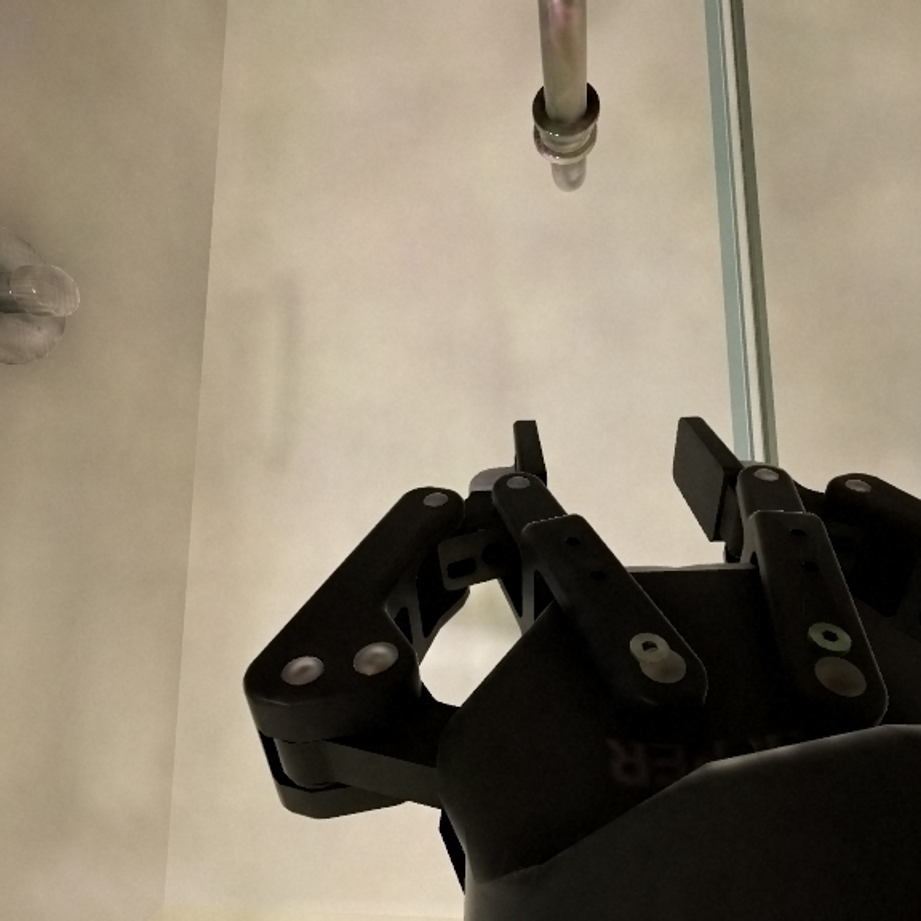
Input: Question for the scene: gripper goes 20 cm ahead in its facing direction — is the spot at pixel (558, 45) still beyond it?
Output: Nope
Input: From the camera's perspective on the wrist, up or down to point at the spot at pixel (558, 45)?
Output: up
